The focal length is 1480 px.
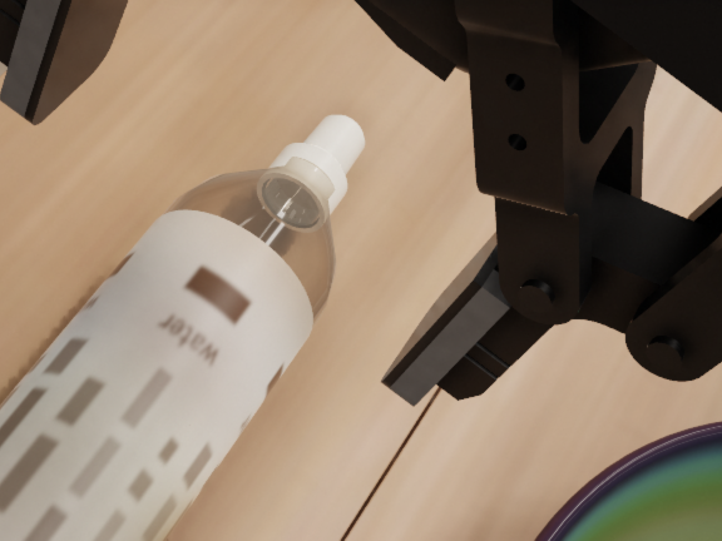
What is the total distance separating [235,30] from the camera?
0.450m

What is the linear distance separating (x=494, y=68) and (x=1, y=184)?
248 mm

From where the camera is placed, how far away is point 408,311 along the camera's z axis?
42.4 cm

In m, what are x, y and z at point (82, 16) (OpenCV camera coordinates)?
(-0.042, -0.038, 0.223)

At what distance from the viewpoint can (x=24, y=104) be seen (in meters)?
0.235

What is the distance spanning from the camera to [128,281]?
349 millimetres

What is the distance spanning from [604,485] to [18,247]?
16.7 cm

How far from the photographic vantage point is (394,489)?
395 millimetres

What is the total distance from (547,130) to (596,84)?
2.2 cm

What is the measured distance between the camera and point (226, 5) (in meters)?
0.453

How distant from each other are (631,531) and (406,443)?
0.253 feet

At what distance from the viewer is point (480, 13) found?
168 millimetres

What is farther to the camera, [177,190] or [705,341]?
[177,190]

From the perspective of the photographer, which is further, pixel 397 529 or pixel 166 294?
pixel 397 529

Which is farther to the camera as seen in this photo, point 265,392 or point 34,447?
point 265,392

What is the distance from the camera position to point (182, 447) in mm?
330

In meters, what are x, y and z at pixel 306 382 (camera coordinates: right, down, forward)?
(-0.015, 0.030, 0.401)
